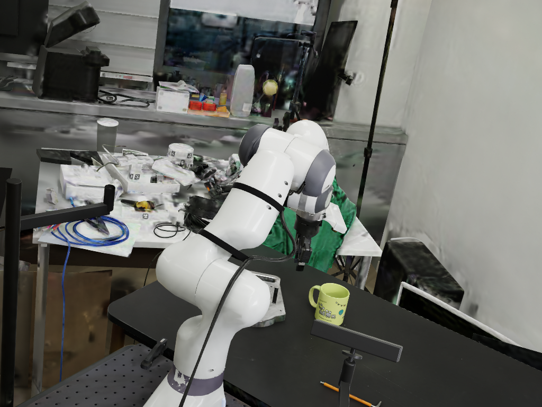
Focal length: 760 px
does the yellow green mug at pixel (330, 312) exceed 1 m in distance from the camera Yes.
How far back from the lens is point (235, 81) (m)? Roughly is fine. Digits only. 3.7
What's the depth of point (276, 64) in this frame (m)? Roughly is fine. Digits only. 3.9
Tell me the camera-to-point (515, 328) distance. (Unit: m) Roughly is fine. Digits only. 3.0
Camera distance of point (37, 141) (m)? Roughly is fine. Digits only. 3.6
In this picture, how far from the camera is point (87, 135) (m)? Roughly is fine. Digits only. 3.6
